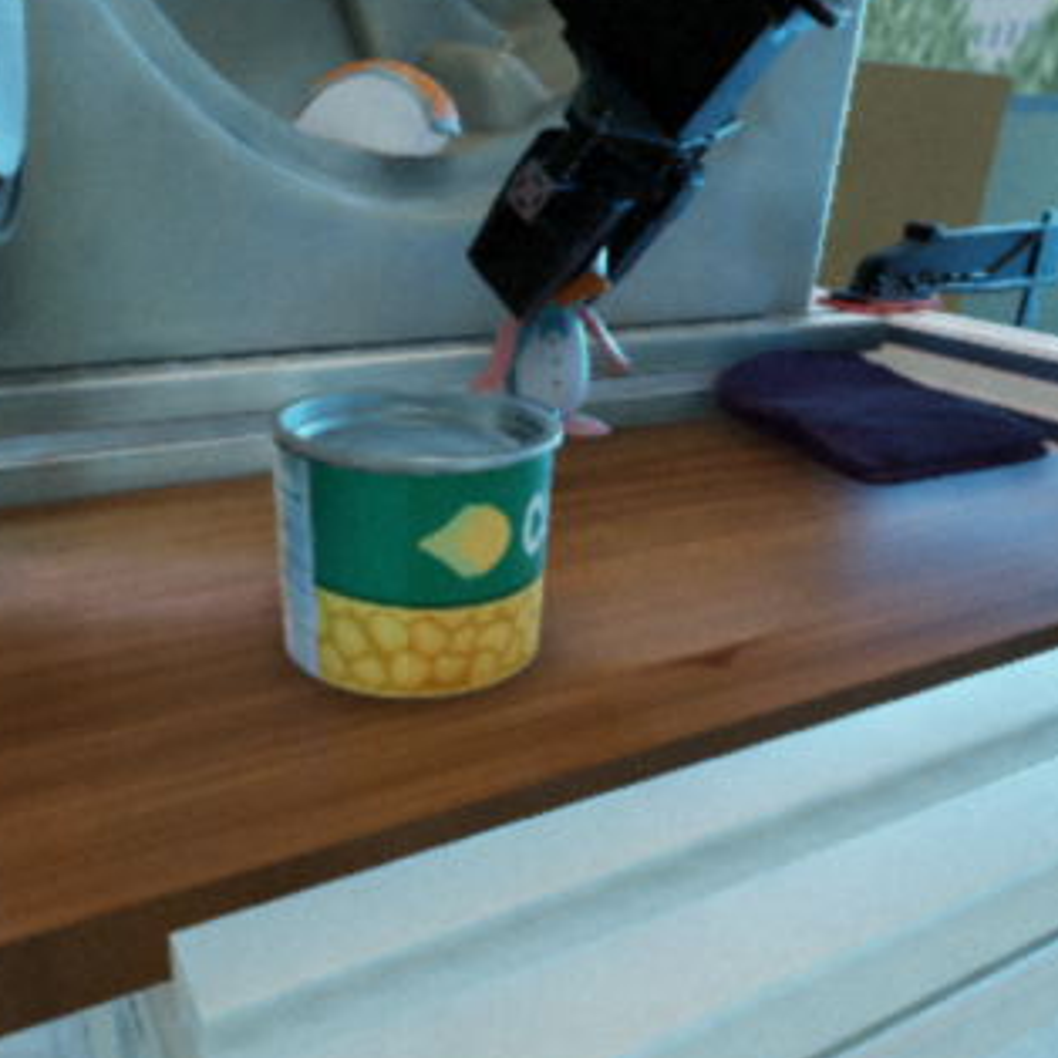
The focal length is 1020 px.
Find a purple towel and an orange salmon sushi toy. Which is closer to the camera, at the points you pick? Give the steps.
Purple towel: pixel (786, 406), depth ≈ 41.5 cm
Orange salmon sushi toy: pixel (429, 116), depth ≈ 35.8 cm
Comparison: 35.8 < 41.5
Closer: orange salmon sushi toy
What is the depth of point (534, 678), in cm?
23.9
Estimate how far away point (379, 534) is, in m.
0.210
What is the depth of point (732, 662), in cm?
25.0
